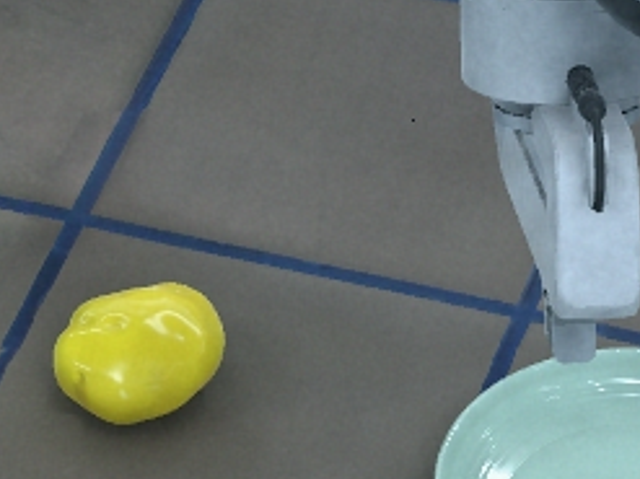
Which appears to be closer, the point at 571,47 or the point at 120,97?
the point at 571,47

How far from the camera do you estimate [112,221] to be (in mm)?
2597

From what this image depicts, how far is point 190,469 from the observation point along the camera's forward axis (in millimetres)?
2461

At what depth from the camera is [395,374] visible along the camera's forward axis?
2514 mm

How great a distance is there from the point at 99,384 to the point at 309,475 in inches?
4.40

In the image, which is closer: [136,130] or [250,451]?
[250,451]

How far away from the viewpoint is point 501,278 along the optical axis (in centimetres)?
257.0

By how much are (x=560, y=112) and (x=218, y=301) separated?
0.533 meters

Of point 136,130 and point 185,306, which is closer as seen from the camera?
point 185,306

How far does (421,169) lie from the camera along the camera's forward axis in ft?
8.636

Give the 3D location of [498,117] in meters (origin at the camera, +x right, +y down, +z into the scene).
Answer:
(0.074, -0.050, 2.087)

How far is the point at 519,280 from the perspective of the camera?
2568 mm

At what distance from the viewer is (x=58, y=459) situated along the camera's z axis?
246.4cm

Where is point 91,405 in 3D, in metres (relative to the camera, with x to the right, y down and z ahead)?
(-0.111, 0.081, 2.456)

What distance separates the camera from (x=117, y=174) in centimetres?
262.5

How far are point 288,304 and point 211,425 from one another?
0.320 feet

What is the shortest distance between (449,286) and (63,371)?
0.222m

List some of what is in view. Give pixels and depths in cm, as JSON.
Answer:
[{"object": "yellow fruit", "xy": [112, 379], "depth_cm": 244.6}]
